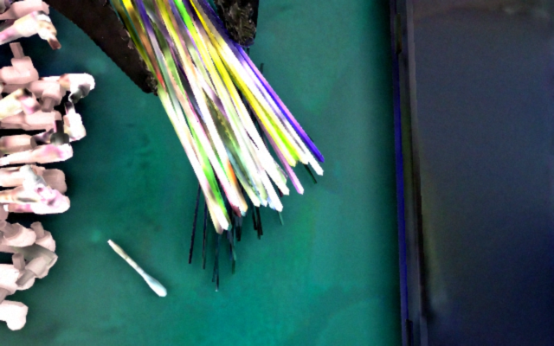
Measured from the camera, the closer of the spot at pixel (270, 167) and the spot at pixel (6, 205) is the spot at pixel (270, 167).
The depth of the cotton swab at (116, 248) is 177 millimeters.
Seen from the camera, the spot at pixel (536, 116) lies further off than the spot at pixel (221, 175) by about 67 millimeters.
